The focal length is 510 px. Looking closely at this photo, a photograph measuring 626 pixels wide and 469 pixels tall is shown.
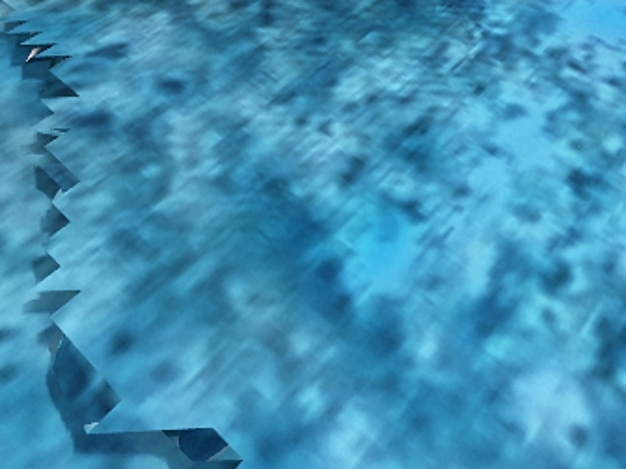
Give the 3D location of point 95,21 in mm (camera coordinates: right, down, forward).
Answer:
(-45, -44, 101)

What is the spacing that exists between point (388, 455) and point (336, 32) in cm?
7.6

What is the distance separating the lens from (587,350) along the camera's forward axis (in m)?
0.070

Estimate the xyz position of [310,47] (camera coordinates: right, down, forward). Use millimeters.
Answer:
(-1, -37, 97)

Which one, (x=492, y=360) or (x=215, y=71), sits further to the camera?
(x=215, y=71)

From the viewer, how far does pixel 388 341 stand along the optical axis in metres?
0.070

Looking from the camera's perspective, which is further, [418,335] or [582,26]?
[582,26]

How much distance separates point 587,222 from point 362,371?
0.043m

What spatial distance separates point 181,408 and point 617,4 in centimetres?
11.7

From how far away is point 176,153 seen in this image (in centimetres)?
8.4

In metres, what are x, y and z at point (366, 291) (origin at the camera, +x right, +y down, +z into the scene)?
(0.007, 0.008, 0.073)

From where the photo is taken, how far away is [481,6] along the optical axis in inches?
4.12

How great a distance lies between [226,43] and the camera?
97 millimetres

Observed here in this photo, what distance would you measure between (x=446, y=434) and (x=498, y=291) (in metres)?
0.021

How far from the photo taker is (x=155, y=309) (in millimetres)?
71

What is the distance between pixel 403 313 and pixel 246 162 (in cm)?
3.5

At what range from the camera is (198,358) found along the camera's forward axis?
0.068 meters

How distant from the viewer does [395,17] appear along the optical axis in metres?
0.102

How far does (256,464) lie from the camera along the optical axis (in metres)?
0.062

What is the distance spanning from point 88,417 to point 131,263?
0.069ft

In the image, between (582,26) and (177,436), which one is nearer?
(177,436)
